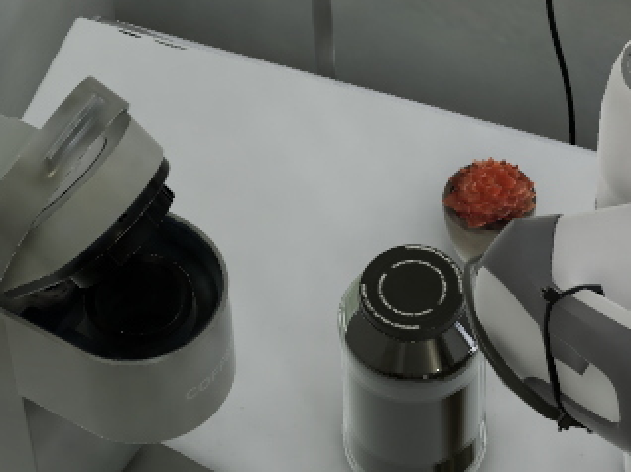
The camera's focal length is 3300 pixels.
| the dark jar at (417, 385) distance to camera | 1.97 meters |
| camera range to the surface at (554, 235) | 1.69 meters |
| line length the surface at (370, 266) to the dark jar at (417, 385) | 0.08 meters |
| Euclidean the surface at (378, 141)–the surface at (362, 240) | 0.08 meters |
